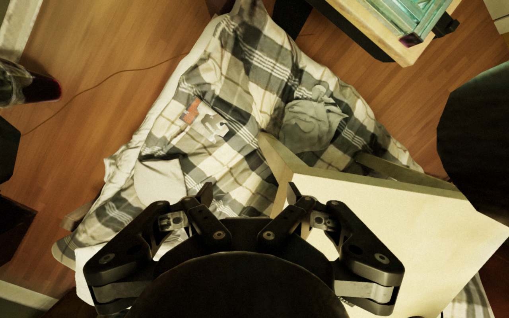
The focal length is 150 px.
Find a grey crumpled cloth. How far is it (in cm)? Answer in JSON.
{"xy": [307, 121], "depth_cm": 51.5}
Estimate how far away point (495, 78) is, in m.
0.014
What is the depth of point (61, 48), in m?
1.030
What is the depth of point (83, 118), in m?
1.163
